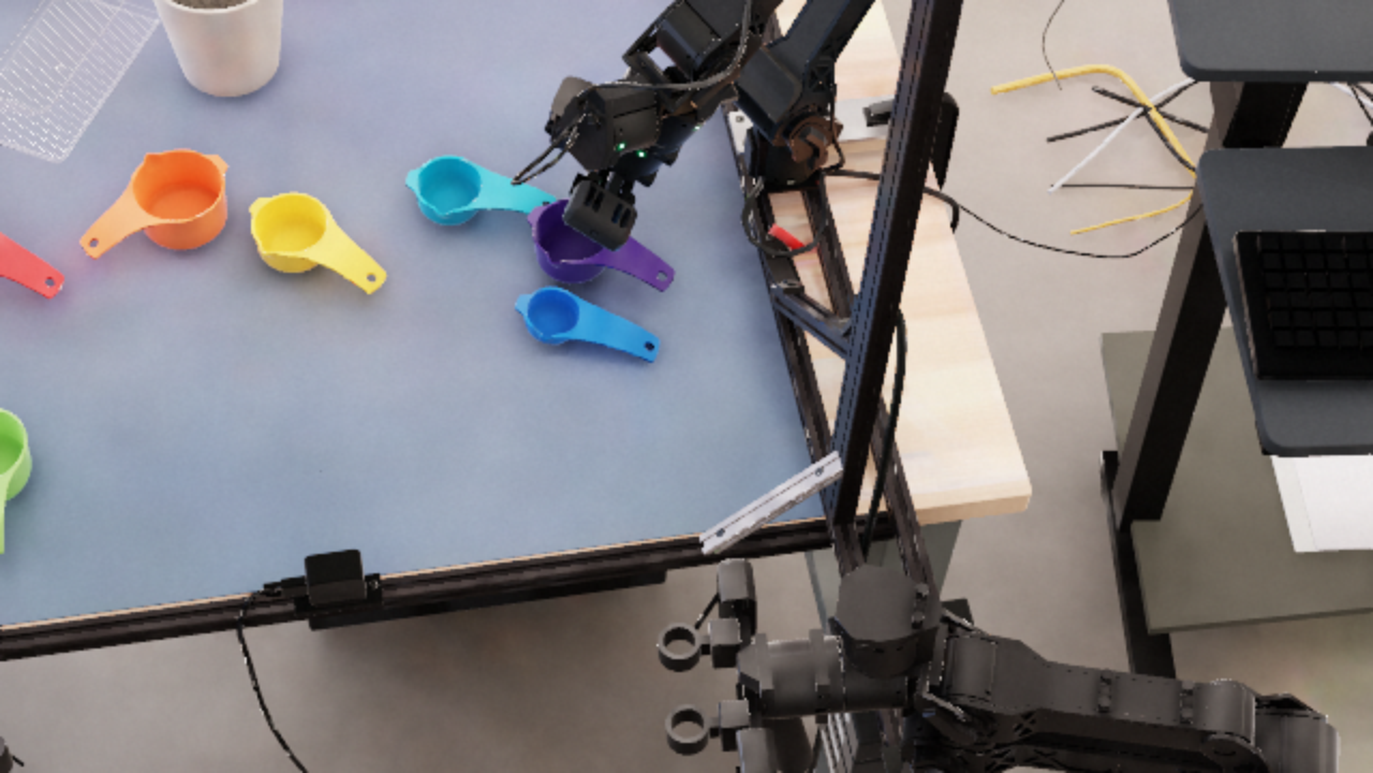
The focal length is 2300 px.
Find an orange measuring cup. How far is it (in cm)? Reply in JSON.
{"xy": [196, 192], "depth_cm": 216.5}
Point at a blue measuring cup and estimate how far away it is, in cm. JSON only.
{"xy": [552, 318], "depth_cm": 210.2}
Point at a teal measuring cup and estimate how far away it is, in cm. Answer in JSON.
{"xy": [440, 187], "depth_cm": 217.9}
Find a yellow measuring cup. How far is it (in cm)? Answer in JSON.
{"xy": [288, 217], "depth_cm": 214.4}
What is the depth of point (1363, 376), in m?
2.03
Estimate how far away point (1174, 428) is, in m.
2.67
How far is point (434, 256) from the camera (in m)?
2.14
